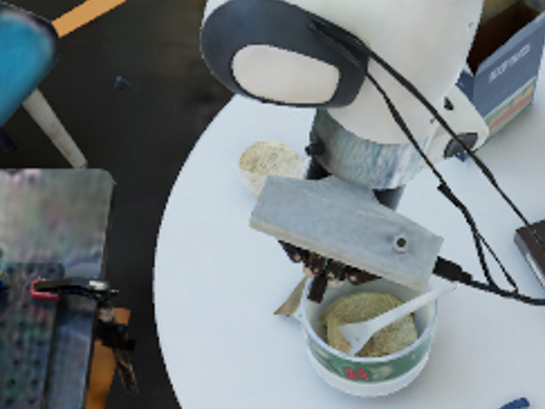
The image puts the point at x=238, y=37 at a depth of 0.8m.
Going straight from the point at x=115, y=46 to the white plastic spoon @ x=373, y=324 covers 1.9m.
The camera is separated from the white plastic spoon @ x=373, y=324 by 1.1m.
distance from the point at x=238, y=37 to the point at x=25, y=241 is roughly 0.7m
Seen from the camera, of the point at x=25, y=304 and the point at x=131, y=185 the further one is the point at x=131, y=185.
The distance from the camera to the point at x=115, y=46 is 2.9m.
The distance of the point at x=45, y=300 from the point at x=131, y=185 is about 1.3m.
